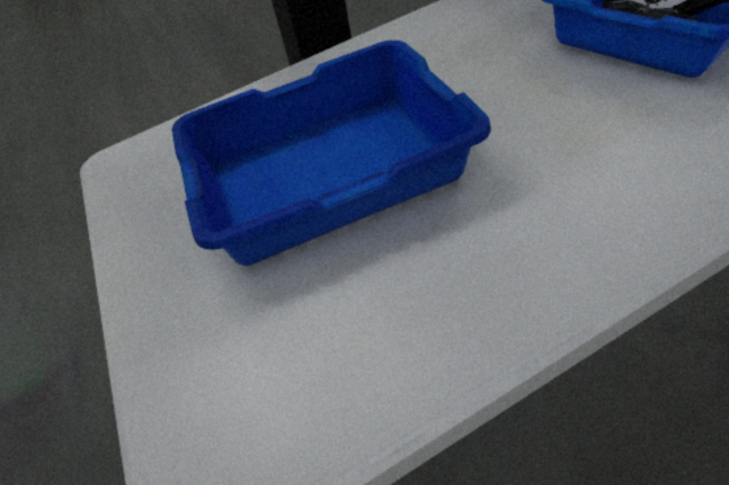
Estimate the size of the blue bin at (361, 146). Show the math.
Real span ≈ 32.0 cm
Opposite edges: (184, 202), (465, 94)
Apparent span = sqrt((465 - 184)^2 + (202 - 94)^2) = 301 px
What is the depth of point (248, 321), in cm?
46.9
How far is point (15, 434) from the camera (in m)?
1.271
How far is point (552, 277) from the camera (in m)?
0.440
